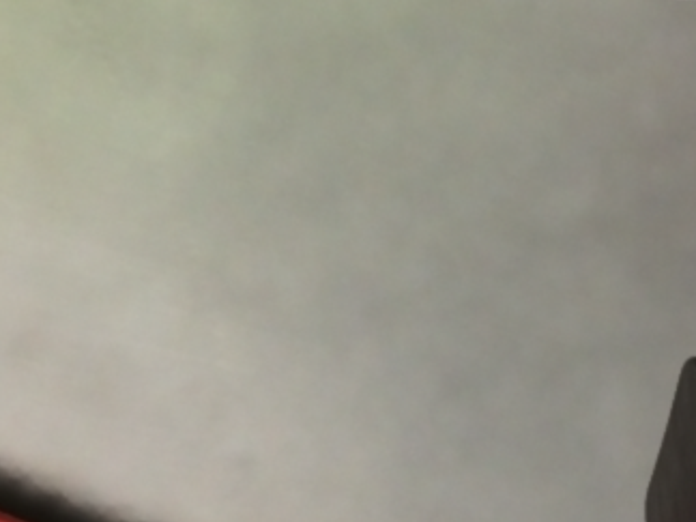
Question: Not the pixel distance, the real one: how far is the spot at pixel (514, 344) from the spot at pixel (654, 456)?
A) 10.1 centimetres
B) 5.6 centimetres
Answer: B

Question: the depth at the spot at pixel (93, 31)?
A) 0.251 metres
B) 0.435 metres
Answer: A

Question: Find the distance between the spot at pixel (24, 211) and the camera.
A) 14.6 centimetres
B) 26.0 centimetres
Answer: B

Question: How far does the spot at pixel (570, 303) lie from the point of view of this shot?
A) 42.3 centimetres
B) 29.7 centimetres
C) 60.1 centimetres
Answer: B

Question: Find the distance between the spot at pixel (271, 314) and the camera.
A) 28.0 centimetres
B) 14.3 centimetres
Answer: A

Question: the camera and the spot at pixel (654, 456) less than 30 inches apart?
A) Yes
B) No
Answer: A

